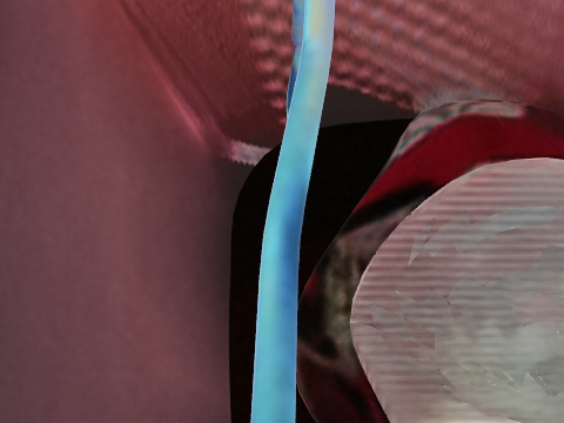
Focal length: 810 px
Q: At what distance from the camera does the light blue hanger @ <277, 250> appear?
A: 11.8 centimeters.
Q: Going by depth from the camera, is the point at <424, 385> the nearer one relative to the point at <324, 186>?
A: Yes.
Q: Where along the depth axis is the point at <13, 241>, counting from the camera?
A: 27.4 centimeters.
